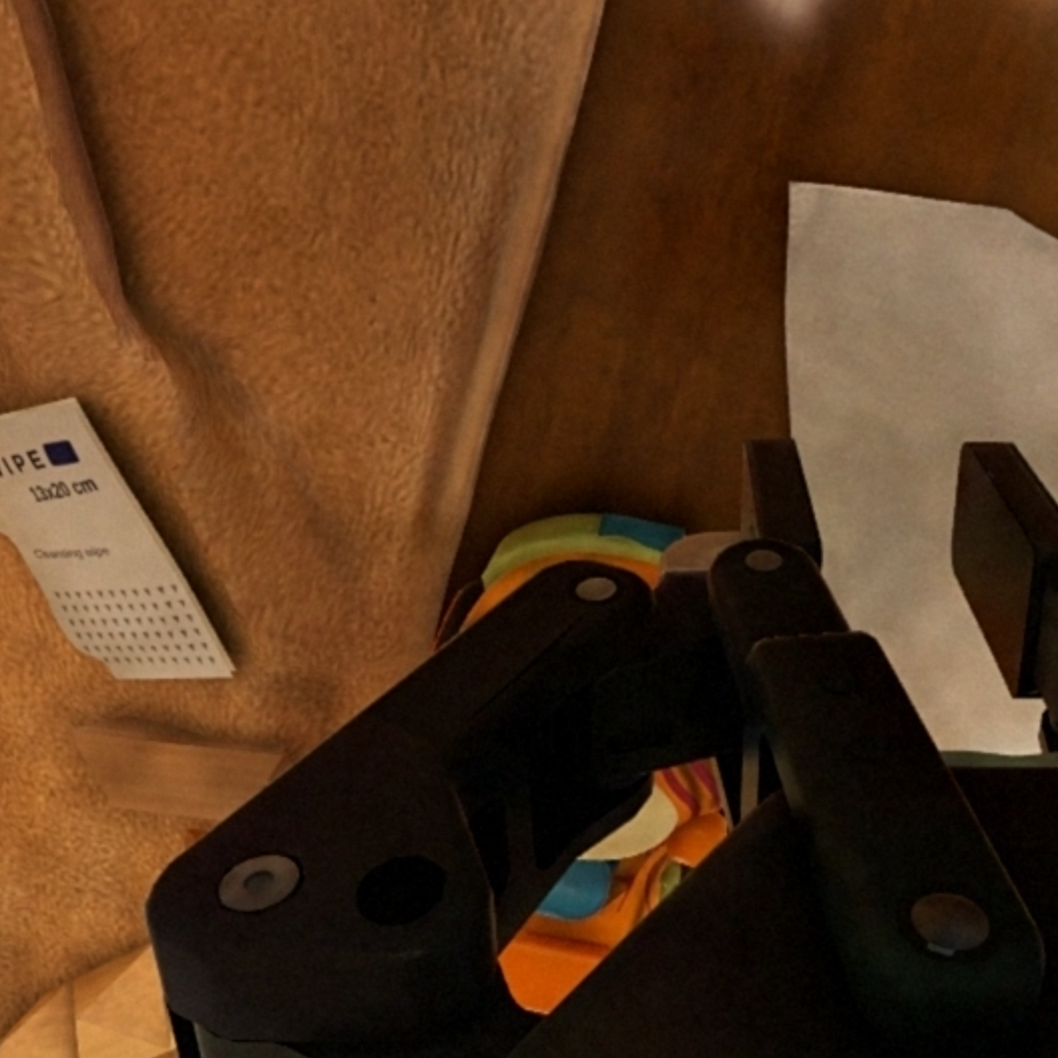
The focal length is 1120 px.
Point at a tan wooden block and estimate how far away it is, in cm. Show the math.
Location: (161, 775)
Opposite edges: (168, 812), (183, 729)
Size in the image = sqrt((183 - 168)^2 + (812 - 729)^2) = 84 px
Actual size ≈ 2.2 cm
Depth = focal length * actual size / size in the image = 1120 * 2.2 / 84 = 29.3 cm
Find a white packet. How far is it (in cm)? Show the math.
Location: (107, 551)
Opposite edges: (2, 415), (180, 678)
Size in the image = sqrt((180 - 2)^2 + (678 - 415)^2) = 318 px
Actual size ≈ 7.9 cm
Depth = focal length * actual size / size in the image = 1120 * 7.9 / 318 = 27.8 cm
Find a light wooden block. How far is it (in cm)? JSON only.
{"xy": [101, 1024], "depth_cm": 33.5}
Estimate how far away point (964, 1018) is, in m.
0.066
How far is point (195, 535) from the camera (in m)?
0.276
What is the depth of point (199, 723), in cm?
30.7
